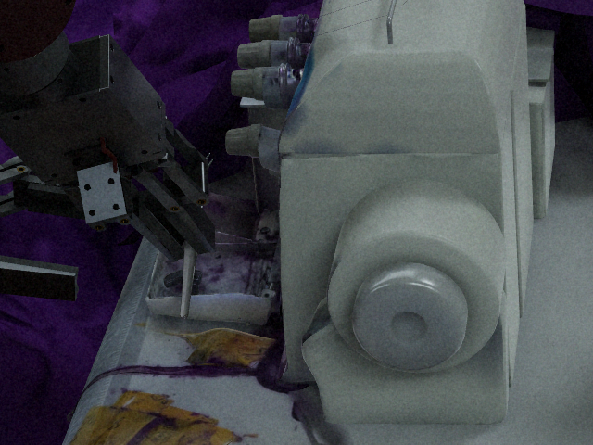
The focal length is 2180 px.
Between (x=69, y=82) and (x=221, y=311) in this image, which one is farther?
(x=221, y=311)

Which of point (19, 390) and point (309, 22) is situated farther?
point (19, 390)

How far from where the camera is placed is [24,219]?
253.3 cm

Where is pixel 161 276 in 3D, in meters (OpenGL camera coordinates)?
(-0.092, -0.037, -1.485)

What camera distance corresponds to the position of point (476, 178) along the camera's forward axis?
1285 millimetres

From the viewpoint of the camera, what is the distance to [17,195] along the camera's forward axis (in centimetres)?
153.6

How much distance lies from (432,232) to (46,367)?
112.3 centimetres

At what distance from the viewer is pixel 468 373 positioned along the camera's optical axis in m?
1.318

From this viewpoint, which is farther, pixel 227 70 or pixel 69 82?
pixel 227 70

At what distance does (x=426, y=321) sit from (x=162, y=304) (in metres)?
0.262

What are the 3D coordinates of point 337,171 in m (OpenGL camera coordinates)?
(0.025, 0.031, -1.295)

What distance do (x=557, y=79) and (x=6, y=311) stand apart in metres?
0.977

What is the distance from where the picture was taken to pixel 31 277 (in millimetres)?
1442

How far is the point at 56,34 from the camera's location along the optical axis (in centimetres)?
113.2

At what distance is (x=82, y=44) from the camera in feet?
4.215

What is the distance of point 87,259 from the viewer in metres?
2.547

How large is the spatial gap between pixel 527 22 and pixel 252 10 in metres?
0.273
